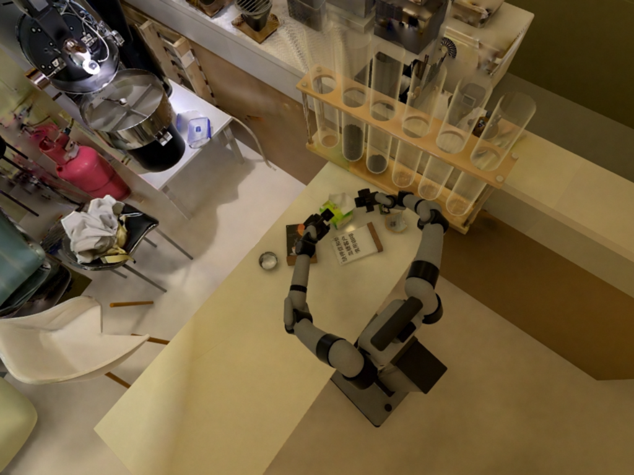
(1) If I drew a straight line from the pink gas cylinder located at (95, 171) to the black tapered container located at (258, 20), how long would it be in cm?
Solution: 168 centimetres
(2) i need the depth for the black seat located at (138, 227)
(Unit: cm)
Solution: 213 centimetres
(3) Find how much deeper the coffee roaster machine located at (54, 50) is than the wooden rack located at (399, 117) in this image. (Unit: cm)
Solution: 41 centimetres
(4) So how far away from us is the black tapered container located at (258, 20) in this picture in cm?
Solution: 172 centimetres
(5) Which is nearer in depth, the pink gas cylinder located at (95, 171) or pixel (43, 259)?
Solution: pixel (43, 259)
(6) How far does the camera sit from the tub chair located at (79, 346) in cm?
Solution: 204 centimetres
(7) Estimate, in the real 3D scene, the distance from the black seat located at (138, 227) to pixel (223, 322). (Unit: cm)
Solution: 99 centimetres
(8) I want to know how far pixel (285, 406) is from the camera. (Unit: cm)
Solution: 137 centimetres
